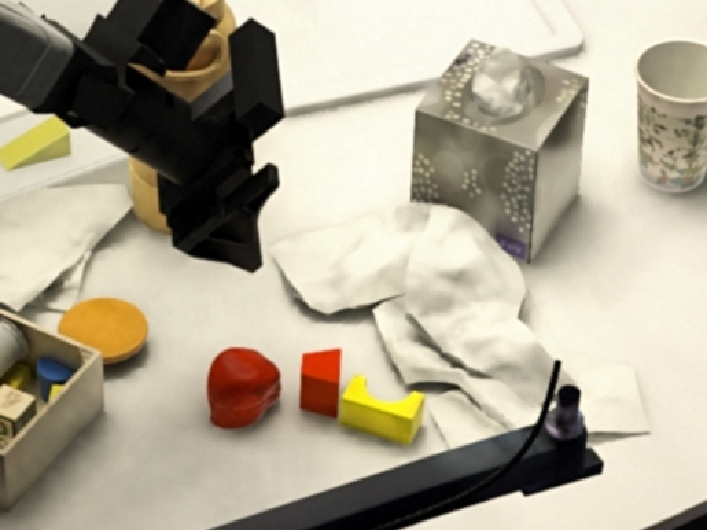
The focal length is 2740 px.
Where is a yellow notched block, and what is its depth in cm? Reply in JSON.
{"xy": [354, 405], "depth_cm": 216.7}
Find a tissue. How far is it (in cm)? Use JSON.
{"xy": [500, 73], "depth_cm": 229.2}
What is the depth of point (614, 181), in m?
2.431
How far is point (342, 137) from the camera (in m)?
2.450
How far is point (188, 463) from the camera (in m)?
2.148
